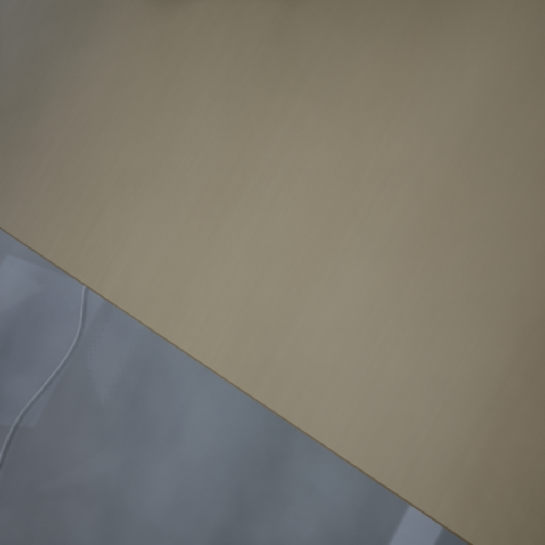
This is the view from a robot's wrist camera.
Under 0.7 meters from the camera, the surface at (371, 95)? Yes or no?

Yes

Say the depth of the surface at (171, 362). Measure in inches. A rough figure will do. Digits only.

45

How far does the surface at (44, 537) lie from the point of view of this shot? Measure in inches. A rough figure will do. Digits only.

46

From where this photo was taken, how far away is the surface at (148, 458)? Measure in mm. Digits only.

1122

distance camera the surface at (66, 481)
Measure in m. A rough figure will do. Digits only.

1.18

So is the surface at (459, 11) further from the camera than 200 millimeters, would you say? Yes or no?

Yes

